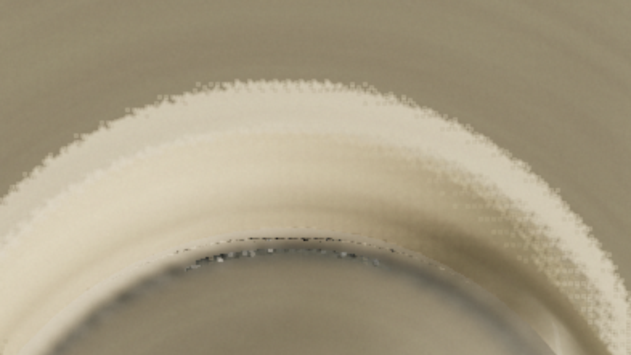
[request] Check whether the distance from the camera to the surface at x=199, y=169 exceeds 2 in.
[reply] Yes.
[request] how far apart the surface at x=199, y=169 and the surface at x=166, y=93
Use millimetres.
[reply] approx 7 mm
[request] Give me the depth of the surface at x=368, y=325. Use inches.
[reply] Somewhere near 4.2 in.
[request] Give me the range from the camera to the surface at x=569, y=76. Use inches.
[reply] That's 3.7 in.
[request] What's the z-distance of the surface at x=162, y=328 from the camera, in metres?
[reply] About 0.106 m.
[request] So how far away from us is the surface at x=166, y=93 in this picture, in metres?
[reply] Depth: 0.102 m.
